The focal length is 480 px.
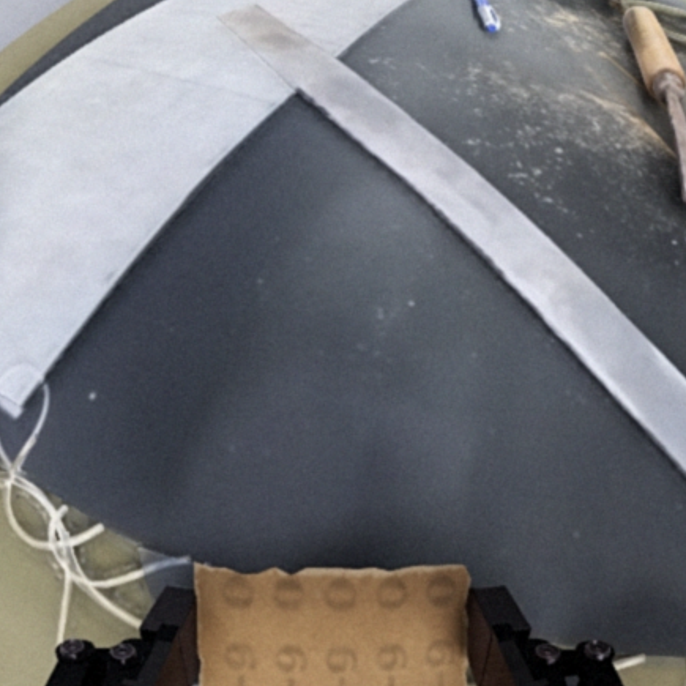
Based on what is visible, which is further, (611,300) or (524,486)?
(611,300)

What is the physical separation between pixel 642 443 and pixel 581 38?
1.067 feet

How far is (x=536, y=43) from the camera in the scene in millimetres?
285

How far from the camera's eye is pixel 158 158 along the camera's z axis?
0.664ft

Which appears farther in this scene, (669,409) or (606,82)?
(606,82)

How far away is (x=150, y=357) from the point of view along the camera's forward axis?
156mm

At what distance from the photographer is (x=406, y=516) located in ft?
0.443

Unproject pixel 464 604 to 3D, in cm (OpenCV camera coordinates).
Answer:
(2.7, 5.9, 9.6)

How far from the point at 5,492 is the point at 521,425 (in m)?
0.174

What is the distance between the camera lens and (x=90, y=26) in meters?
0.279

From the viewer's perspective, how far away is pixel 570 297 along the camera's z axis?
0.578 ft

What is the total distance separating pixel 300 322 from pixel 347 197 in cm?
6.3

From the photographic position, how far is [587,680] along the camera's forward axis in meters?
0.061

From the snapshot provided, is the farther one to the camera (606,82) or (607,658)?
(606,82)

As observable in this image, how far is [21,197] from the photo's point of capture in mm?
193

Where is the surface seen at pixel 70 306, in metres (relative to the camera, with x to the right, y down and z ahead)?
(-0.104, -0.013, 0.164)

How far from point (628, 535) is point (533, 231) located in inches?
4.96
